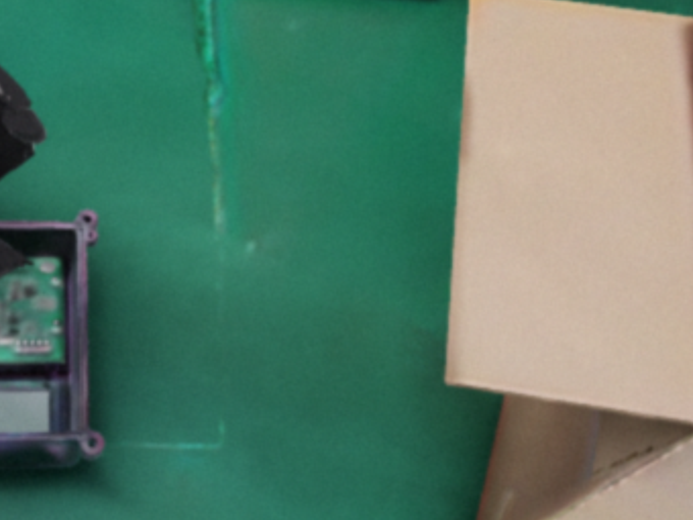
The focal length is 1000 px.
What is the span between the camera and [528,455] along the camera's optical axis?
1.188 feet

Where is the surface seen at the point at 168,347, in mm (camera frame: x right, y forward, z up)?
(-69, 385, -34)

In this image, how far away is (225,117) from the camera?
45.5 cm

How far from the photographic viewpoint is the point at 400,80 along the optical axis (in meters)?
0.50

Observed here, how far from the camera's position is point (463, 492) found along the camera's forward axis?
38.9 centimetres

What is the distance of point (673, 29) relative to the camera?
0.34m

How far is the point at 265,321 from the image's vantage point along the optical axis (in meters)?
0.40

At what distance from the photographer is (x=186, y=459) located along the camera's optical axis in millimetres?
364

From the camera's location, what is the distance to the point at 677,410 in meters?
0.27

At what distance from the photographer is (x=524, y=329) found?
29.2 cm
